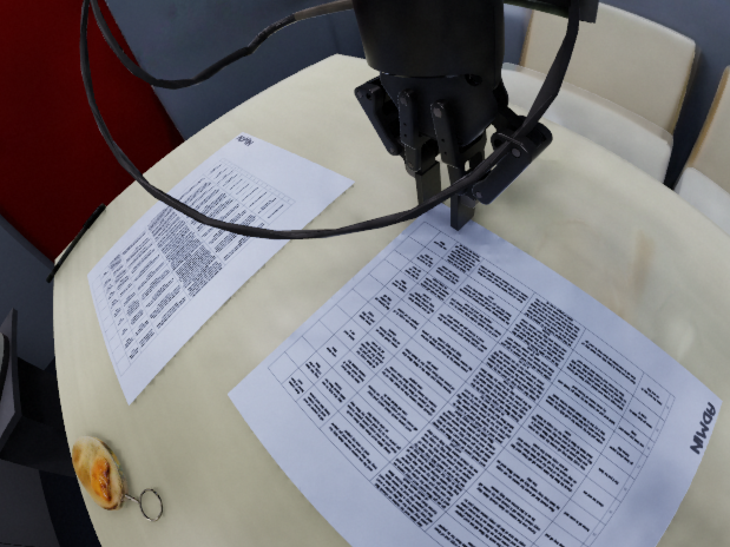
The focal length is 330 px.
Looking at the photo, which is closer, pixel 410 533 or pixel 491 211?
pixel 410 533

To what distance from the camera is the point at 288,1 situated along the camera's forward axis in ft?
3.628

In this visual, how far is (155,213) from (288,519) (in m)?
0.353

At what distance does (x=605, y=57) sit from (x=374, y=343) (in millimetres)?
1395

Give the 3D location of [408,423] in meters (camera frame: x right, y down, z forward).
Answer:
(0.025, 0.086, 0.174)

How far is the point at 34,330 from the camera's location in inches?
42.85

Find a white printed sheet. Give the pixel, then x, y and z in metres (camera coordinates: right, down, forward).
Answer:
(143, 317), at (-0.204, 0.041, 0.256)

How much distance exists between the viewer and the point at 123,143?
42.99 inches

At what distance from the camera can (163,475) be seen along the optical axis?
0.580ft

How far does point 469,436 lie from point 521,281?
0.108 meters

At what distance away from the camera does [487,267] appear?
0.716 feet

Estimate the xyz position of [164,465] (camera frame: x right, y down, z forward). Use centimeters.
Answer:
(-14.6, 13.9, 18.1)

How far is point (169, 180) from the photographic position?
378 millimetres

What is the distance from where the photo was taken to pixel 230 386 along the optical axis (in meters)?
0.208

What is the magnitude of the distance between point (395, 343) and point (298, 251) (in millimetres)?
111

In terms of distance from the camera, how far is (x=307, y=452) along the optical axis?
0.175m

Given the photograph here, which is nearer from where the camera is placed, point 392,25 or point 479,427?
point 392,25

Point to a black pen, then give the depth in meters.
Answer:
(79, 235), 0.363 meters

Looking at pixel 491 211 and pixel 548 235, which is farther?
pixel 491 211
